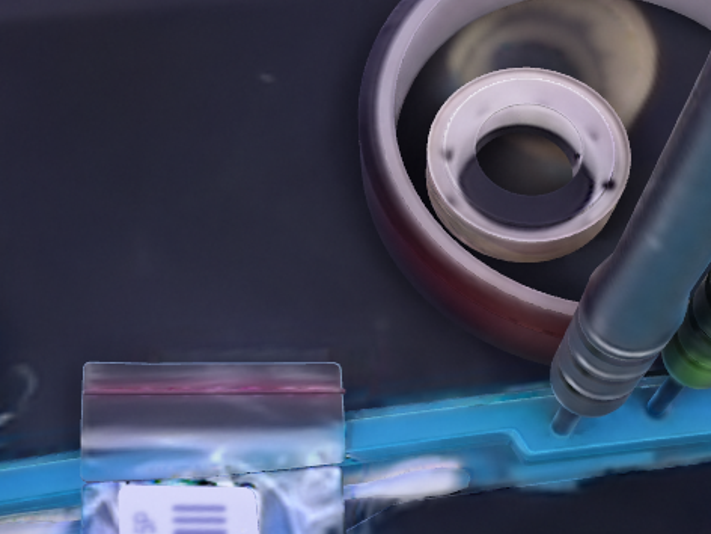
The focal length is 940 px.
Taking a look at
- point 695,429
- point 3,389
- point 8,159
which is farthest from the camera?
point 8,159

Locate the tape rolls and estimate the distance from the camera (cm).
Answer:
(427,23), 18.4 cm

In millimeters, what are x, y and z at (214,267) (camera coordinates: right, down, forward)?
(-27, 0, 180)

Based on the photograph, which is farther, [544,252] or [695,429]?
[544,252]

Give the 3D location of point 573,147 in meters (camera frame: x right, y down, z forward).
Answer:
(0.041, -0.023, 0.180)

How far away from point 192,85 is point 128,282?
1.79 inches

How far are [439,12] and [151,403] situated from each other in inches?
3.70

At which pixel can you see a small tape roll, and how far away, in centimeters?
[609,160], 17.2 centimeters

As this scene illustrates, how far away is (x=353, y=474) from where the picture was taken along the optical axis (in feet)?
0.521

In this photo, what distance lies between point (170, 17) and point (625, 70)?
0.097 m

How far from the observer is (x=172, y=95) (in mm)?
197

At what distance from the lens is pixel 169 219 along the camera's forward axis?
0.184 metres

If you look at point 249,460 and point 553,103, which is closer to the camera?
point 249,460

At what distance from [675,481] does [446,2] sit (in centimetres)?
9.9

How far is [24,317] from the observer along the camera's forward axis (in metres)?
0.177

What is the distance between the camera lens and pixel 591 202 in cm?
16.8

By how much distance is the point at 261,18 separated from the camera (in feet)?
0.669

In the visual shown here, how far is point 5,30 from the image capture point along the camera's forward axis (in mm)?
206

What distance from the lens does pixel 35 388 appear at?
17.1 centimetres
